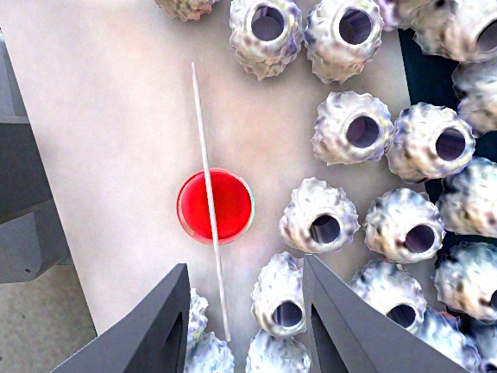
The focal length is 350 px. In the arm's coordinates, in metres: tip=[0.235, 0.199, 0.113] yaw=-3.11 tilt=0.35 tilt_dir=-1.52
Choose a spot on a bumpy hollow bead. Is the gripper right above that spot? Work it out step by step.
Bumpy hollow bead: pixel (463, 268)
Where the gripper would land: (246, 209)
Offset right in the picture ≈ 0.111 m
Offset up in the picture ≈ -0.030 m
Picture right, in the arm's axes = (cos(yaw), sin(yaw)) = (cos(-3.11), sin(-3.11)) = (-1.000, -0.032)
Picture up, in the arm's axes = (-sin(yaw), cos(yaw)) = (0.032, -1.000)
Move = offset right × picture right + offset up × picture up = 0.111 × (-1.000, -0.032) + (-0.030) × (0.032, -1.000) = (-0.112, 0.026) m
New position = tip + move = (0.235, 0.199) + (-0.112, 0.026) = (0.123, 0.225) m
Length of the move = √((-0.112)² + 0.026²) = 0.115 m
Lined up (within 0.02 m)? 0.115 ≥ 0.02, so no
